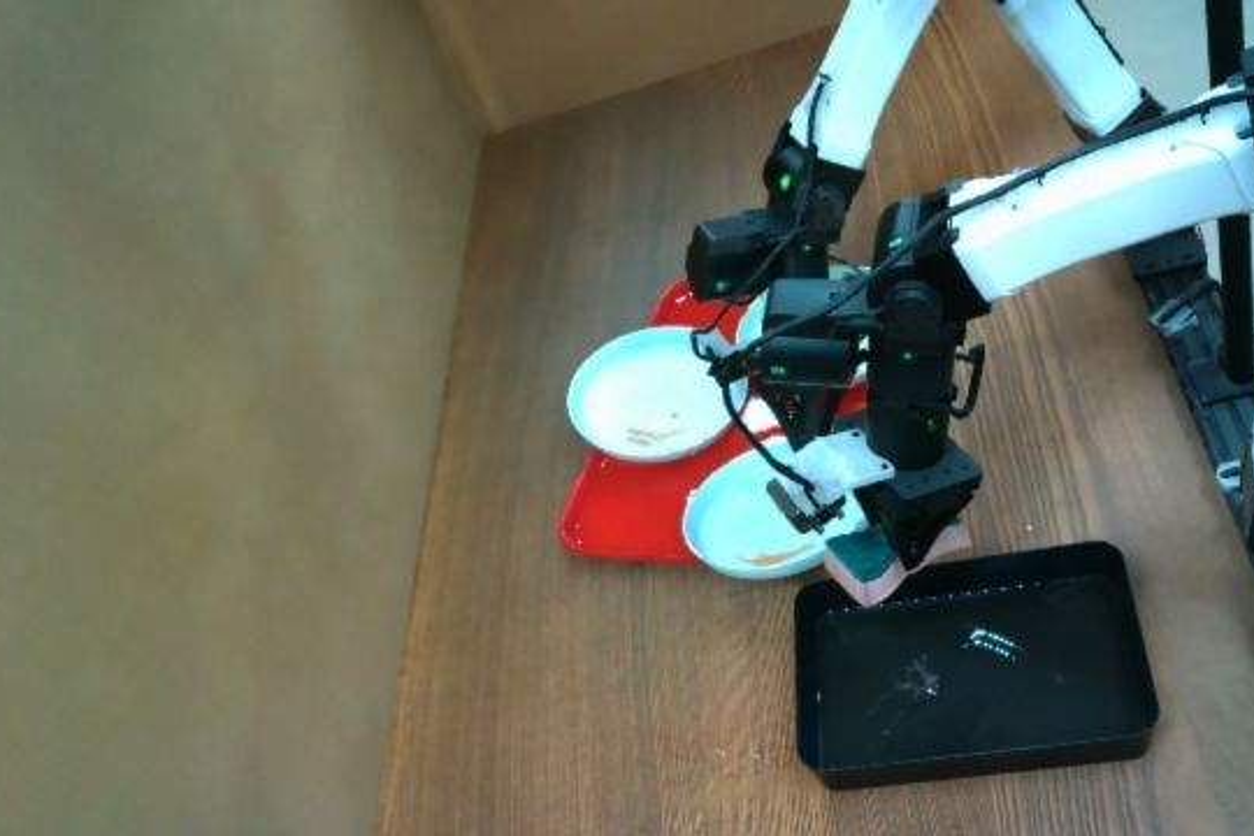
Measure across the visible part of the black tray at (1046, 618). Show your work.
True size: about 27.0 cm
Edges: (794, 684), (1144, 647)
Apparent size = sqrt((1144 - 794)^2 + (684 - 647)^2) = 352 px
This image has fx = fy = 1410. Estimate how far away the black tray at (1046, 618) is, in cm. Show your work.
Distance = focal length * true size / apparent size = 1410 * 27.0 / 352 = 108.2 cm
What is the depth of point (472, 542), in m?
1.398
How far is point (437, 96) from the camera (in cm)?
181.6
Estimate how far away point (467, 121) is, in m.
1.923
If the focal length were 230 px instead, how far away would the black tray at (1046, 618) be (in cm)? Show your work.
Distance = focal length * true size / apparent size = 230 * 27.0 / 352 = 17.6 cm
